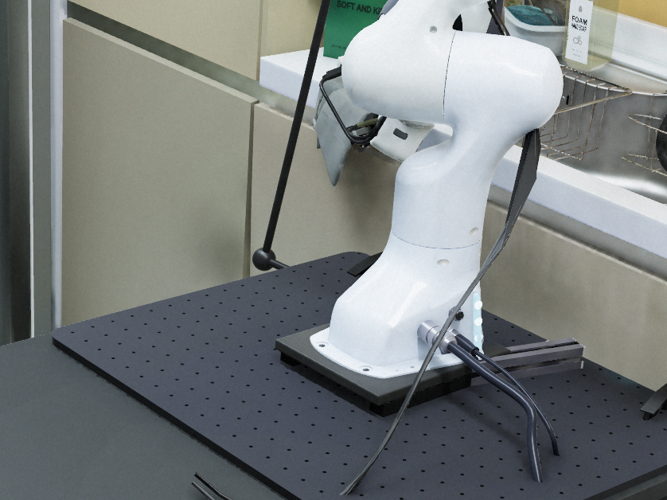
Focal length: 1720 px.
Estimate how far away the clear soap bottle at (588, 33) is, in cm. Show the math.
Real size ~ 8.7 cm
Endpoints: (564, 32), (614, 36)
Apparent size = sqrt((614 - 564)**2 + (36 - 32)**2) = 50 px
Distance from the camera = focal length * real size / apparent size = 1720 * 8.7 / 50 = 299.3 cm
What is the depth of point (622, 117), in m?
2.948
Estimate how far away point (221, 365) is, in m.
2.089
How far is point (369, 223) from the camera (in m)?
2.817
